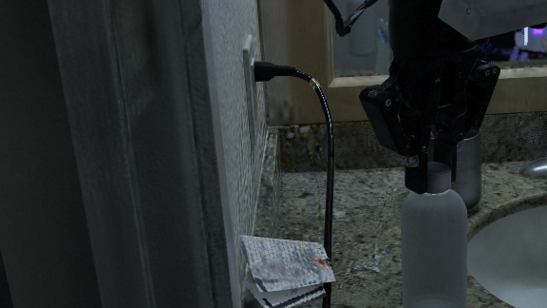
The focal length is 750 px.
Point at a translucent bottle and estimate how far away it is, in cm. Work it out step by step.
Position in the image: (444, 231)
Edges: (401, 263), (466, 263)
Size in pixels = 466 - 401 = 65 px
Actual size: about 5.7 cm
Depth = focal length * actual size / size in pixels = 750 * 5.7 / 65 = 65.8 cm
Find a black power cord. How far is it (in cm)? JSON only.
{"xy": [264, 67], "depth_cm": 86.0}
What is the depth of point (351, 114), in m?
1.123
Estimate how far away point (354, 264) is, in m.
0.896
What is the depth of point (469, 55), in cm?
61.5
